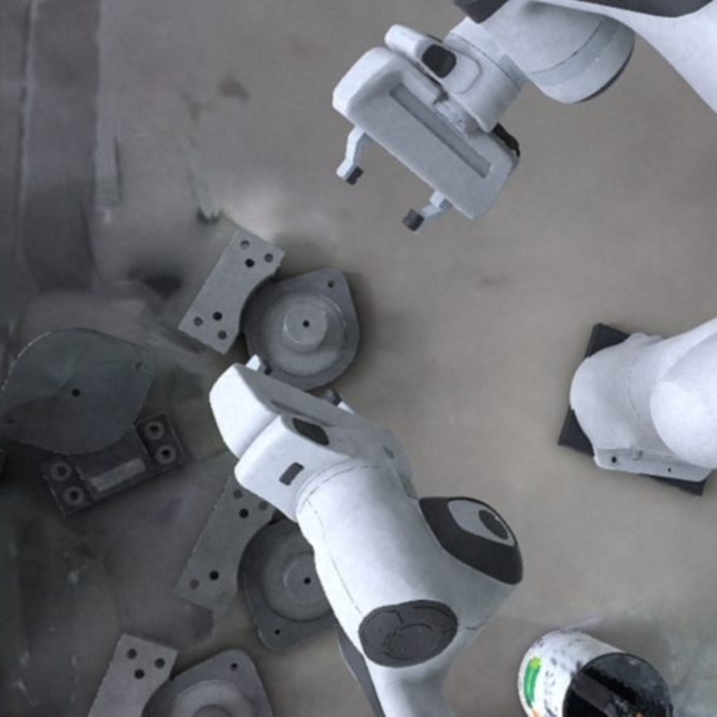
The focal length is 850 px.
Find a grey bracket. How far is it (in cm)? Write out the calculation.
Location: (297, 312)
Edges: (207, 279), (356, 348)
Size in the image = sqrt((356 - 207)^2 + (348 - 279)^2) = 164 px
Physical size: about 19.8 cm
Depth = focal length * physical size / size in the image = 850 * 19.8 / 164 = 102.6 cm
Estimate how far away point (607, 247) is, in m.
1.164
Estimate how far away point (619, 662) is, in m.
0.925
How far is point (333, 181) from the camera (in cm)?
110.0
